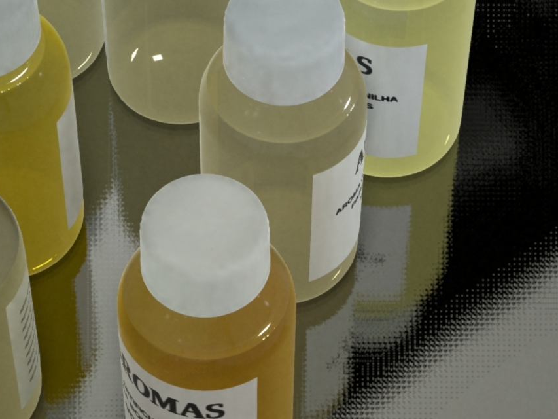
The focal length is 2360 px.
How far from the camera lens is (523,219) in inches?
25.65

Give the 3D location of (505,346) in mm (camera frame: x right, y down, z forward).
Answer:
(60, 36, 628)

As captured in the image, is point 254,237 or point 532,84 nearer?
point 254,237

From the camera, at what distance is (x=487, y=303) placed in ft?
2.086

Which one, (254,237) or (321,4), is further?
(321,4)

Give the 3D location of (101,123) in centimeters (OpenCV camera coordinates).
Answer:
(-5.0, -2.4, 66.9)

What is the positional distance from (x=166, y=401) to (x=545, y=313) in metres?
0.125

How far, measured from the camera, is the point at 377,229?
64.9 cm

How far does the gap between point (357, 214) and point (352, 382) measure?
0.044 metres

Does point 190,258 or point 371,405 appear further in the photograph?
point 371,405

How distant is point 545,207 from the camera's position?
0.654 m

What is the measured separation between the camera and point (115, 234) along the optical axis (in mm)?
647

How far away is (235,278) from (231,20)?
0.234ft

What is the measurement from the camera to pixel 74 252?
0.644 m

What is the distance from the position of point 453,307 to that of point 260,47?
4.40 inches

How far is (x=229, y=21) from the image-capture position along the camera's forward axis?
56.4cm

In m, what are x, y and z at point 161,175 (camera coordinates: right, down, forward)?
(-0.033, -0.009, 0.659)

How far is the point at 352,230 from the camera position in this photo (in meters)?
0.622

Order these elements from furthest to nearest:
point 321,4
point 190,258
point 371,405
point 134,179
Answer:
point 134,179, point 371,405, point 321,4, point 190,258

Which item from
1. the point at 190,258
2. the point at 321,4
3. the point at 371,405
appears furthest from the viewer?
the point at 371,405

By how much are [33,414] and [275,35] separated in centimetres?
12.6

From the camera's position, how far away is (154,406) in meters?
0.564

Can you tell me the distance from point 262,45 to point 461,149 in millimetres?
121
